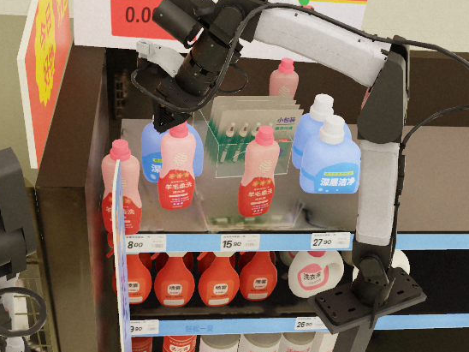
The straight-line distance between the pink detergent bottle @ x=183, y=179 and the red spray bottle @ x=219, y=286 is 0.29 m.
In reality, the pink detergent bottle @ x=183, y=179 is 0.06 m wide.
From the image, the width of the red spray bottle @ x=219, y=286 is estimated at 0.09 m.
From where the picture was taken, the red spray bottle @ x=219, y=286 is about 1.31 m away.
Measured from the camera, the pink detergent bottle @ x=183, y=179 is 1.16 m away.
